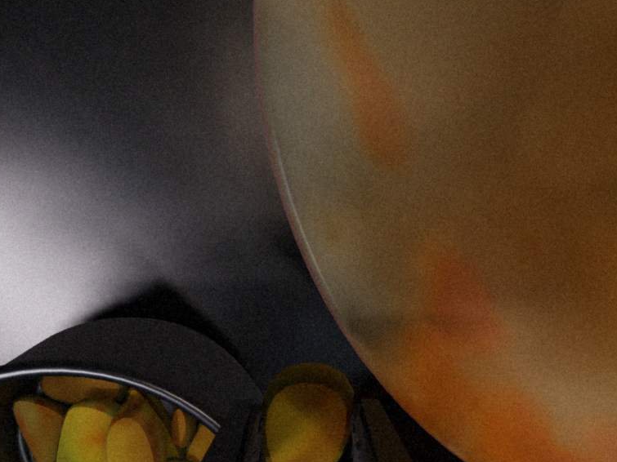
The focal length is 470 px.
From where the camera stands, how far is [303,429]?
0.387 feet

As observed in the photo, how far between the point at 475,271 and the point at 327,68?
0.08m

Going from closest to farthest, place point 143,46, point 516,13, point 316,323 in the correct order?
point 516,13 → point 143,46 → point 316,323

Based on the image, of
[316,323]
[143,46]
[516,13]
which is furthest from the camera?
[316,323]

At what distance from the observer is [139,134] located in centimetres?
22.4

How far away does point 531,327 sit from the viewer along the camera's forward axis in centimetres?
16.3

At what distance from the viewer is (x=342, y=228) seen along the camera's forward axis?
15.6cm

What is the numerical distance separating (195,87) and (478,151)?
13.4 cm

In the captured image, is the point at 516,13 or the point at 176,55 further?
the point at 176,55

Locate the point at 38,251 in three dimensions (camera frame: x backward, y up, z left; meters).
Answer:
(-0.233, -0.010, 0.133)

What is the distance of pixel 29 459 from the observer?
0.816 feet

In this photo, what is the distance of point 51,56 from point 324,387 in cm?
19.7

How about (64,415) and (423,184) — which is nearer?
(423,184)

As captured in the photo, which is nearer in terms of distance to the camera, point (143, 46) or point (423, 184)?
point (423, 184)

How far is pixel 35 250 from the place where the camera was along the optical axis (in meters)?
0.23

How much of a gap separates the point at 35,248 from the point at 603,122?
246 mm

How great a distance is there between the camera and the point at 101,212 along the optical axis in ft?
0.76

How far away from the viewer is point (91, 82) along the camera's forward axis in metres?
0.22

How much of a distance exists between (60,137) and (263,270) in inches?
4.54

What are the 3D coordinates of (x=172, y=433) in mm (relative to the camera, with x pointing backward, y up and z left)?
(-240, -102, 69)

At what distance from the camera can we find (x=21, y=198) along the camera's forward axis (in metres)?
0.23

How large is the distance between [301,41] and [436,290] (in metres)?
0.09

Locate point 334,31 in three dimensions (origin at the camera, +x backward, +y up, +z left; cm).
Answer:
(-14.5, 6.1, -0.8)
